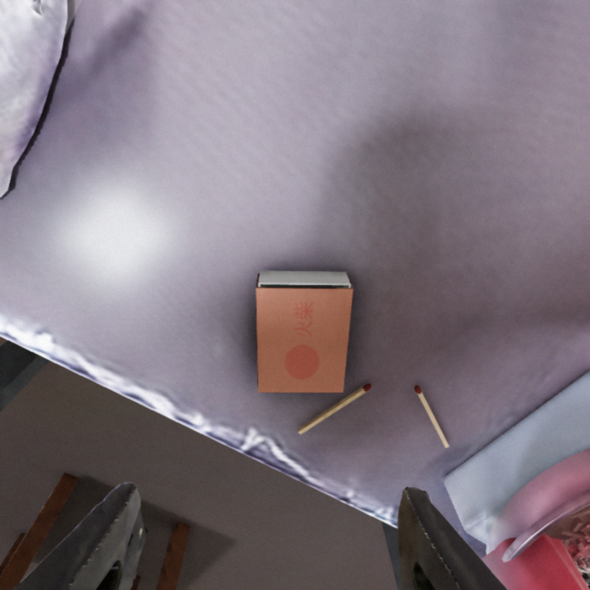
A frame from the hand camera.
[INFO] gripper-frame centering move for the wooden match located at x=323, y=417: right: 2.0 cm, then down: 4.4 cm
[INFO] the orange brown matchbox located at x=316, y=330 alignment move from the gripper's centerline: right: 1.5 cm, then up: 1.0 cm
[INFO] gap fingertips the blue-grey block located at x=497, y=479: 13.4 cm
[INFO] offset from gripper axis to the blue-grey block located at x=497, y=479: right: 10.0 cm, then down: 6.8 cm
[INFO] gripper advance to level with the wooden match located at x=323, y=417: 7.3 cm
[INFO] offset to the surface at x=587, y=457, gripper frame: right: 12.2 cm, then down: 3.8 cm, then forward: 4.4 cm
